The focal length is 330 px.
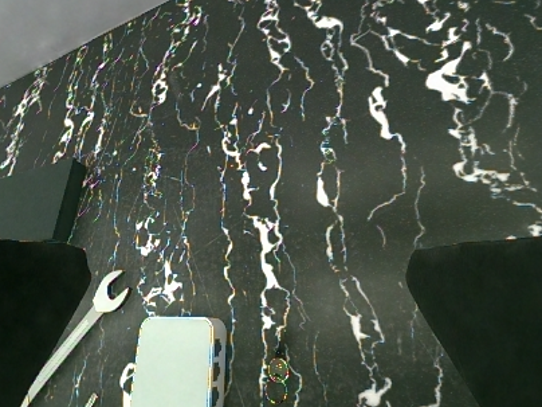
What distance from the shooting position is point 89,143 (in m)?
0.428

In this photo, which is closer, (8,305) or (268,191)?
(8,305)

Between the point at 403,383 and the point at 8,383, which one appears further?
the point at 403,383

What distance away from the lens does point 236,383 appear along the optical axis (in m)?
0.257

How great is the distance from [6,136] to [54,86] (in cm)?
12.2

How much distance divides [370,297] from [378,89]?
17.3cm

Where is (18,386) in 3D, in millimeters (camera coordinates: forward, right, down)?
(65, -50, 35)

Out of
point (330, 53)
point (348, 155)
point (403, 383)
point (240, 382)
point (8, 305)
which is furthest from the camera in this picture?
point (330, 53)

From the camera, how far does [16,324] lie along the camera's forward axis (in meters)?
0.063

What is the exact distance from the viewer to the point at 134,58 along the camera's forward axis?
0.455 m

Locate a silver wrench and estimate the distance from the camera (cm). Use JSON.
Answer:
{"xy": [50, 370], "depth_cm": 31.7}

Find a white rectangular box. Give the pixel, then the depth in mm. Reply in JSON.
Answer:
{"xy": [175, 403], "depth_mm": 244}

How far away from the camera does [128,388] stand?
0.288 meters

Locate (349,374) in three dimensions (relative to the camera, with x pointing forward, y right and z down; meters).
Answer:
(0.233, 0.049, 0.108)

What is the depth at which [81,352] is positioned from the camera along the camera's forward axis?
1.043ft

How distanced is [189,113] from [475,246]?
13.72 inches

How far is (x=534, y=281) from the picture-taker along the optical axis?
6.0 centimetres

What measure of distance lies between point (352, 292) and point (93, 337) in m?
0.248

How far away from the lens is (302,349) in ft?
0.813
